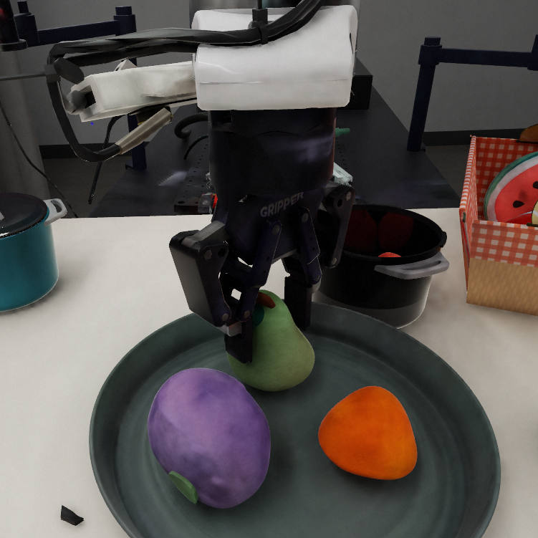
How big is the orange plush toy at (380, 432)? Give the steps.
Actual size ~ 5.3 cm
Endpoints: (329, 458), (408, 419)
Apparent size = sqrt((408 - 329)**2 + (458 - 419)**2) = 88 px
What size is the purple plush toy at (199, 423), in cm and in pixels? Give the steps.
Actual size ~ 7.8 cm
Endpoints: (167, 379), (253, 494)
Apparent size = sqrt((253 - 167)**2 + (494 - 379)**2) = 144 px
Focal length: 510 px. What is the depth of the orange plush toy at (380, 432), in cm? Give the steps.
Distance = focal length * actual size / apparent size = 510 * 5.3 / 88 = 30.7 cm
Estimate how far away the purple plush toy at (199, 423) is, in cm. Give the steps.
Distance = focal length * actual size / apparent size = 510 * 7.8 / 144 = 27.6 cm
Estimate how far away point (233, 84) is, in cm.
19.9
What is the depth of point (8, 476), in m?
0.33
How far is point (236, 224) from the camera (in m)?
0.29
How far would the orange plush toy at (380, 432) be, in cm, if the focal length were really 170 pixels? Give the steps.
Distance = focal length * actual size / apparent size = 170 * 5.3 / 88 = 10.2 cm
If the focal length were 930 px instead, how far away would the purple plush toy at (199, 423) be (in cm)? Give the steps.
Distance = focal length * actual size / apparent size = 930 * 7.8 / 144 = 50.4 cm
